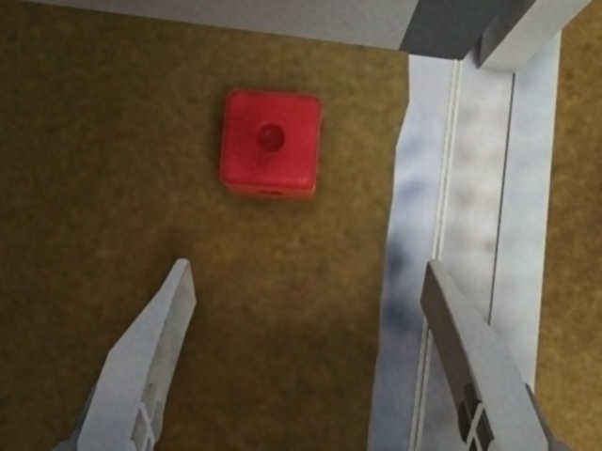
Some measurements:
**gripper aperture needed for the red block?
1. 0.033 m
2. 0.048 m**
1

